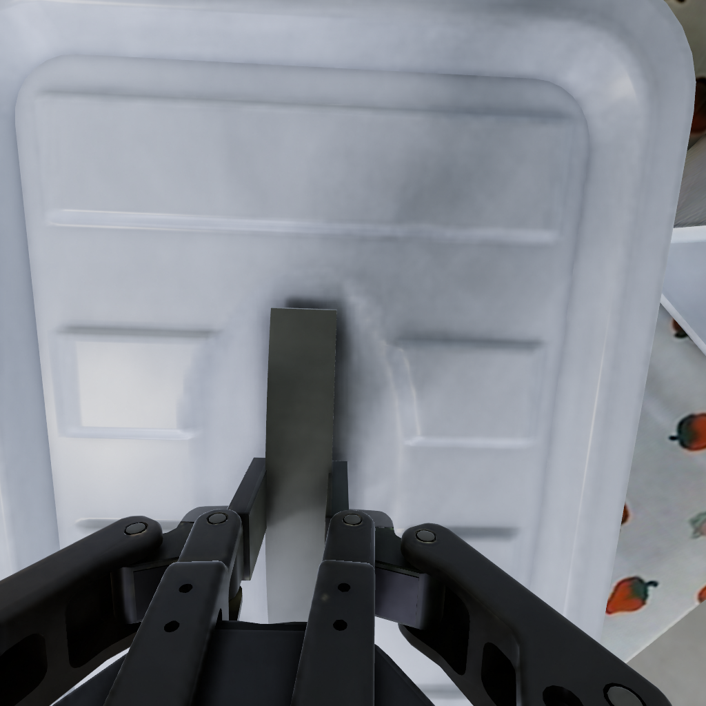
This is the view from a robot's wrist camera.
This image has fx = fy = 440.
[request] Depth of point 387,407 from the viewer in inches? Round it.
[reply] 6 inches, roughly.
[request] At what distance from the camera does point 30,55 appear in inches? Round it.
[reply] Maybe 5 inches.
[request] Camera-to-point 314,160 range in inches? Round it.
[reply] About 6 inches.
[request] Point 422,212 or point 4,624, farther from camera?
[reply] Point 422,212 is the farther one.
